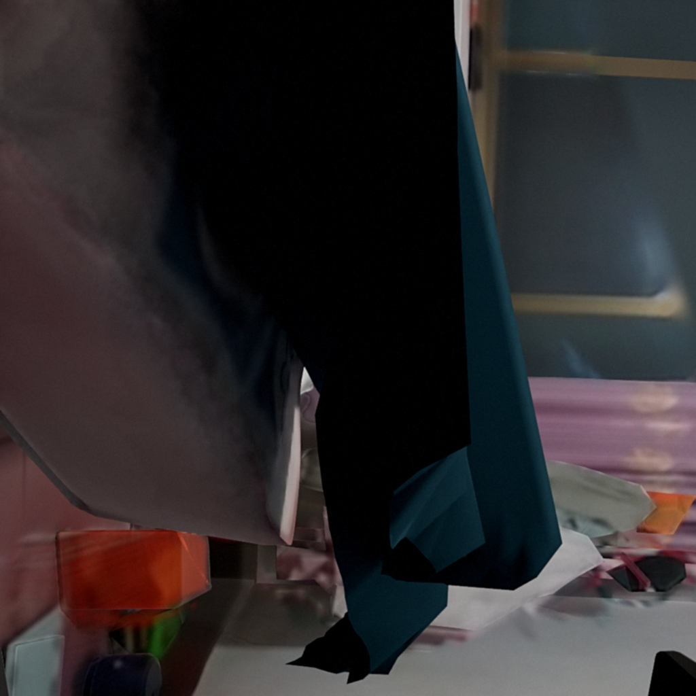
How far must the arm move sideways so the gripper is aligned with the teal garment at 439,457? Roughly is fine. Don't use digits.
Right: two centimetres.
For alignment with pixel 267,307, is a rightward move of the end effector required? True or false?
False.
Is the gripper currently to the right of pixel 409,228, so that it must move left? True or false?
False.
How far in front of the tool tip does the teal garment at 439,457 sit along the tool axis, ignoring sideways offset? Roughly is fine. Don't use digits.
Four centimetres.
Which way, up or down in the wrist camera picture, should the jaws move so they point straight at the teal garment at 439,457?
Up.
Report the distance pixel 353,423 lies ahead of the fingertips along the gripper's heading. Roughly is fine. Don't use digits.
Twelve centimetres.
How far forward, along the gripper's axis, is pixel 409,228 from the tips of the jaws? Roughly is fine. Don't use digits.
Seven centimetres.
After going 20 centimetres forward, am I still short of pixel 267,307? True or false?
False.
